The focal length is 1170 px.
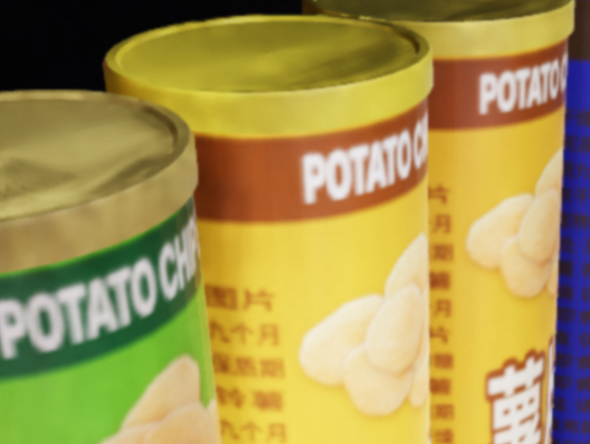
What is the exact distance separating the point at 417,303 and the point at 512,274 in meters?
0.055

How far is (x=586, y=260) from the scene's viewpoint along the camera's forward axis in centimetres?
36.4

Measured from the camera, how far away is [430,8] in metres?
0.303

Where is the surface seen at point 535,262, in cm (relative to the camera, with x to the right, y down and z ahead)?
(6.6, 1.1, 31.8)

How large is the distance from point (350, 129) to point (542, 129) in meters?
0.086

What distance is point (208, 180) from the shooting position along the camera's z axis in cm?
24.0

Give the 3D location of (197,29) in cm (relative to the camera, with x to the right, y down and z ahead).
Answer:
(-2.3, -4.6, 28.8)

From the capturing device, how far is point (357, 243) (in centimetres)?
24.7

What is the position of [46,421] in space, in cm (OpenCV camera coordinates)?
(-4.2, 3.3, 19.9)

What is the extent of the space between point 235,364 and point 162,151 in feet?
0.205

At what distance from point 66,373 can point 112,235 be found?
0.025 meters

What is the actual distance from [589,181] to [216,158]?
0.515 feet

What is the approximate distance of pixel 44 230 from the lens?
0.185 metres

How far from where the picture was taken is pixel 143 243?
0.656ft

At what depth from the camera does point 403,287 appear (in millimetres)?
260

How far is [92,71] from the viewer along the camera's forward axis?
64.9 cm

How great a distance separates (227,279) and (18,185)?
60 millimetres

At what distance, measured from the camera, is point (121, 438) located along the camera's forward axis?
20.7cm
